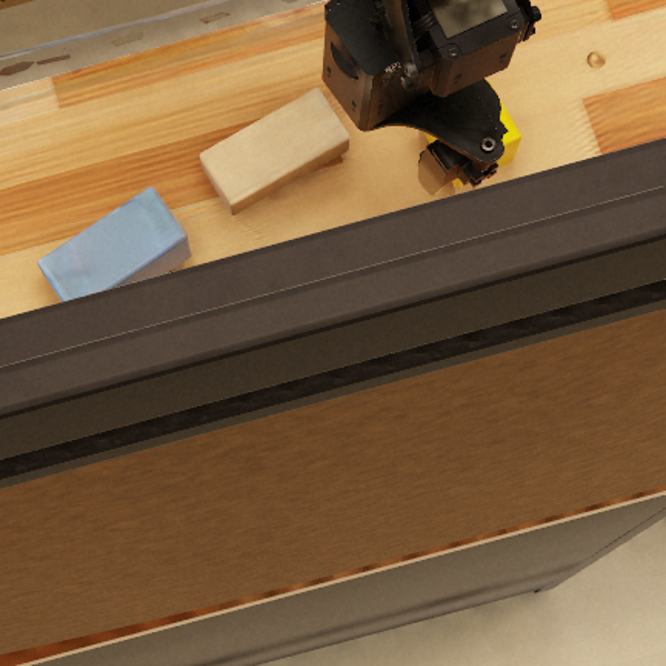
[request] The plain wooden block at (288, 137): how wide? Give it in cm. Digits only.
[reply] 3.1
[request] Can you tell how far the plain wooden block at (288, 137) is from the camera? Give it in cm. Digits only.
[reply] 68.5
